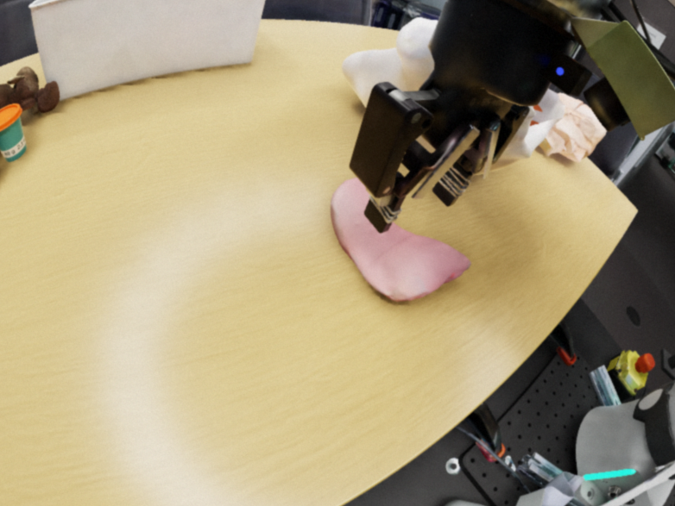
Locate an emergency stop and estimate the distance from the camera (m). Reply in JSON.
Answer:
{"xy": [620, 371], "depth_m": 0.384}

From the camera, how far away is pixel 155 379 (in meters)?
0.19

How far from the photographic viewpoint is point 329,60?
56.7 centimetres

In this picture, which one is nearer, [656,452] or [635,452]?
[656,452]

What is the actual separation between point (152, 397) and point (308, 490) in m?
0.12

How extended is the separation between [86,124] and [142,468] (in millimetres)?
402

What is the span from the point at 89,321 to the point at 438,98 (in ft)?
0.92

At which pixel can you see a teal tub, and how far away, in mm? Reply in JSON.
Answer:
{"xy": [14, 148], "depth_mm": 245}

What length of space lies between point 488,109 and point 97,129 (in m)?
0.43

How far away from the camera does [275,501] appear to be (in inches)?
6.35

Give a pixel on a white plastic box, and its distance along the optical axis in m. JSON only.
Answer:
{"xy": [99, 40], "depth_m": 0.301}

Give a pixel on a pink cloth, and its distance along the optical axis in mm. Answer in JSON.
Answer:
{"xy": [397, 264], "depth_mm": 264}

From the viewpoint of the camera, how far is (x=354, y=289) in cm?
27.0

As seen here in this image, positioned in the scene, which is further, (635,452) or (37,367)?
(635,452)

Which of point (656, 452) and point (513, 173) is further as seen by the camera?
point (513, 173)

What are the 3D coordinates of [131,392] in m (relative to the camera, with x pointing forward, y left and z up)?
(0.179, 0.143, -0.097)

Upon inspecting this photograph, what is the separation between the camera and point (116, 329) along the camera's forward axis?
201 millimetres

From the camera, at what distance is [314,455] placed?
0.18m

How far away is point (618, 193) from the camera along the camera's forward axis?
569 mm

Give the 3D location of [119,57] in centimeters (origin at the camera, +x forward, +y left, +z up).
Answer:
(34.2, 33.3, 27.5)

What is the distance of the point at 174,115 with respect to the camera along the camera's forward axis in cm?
36.2
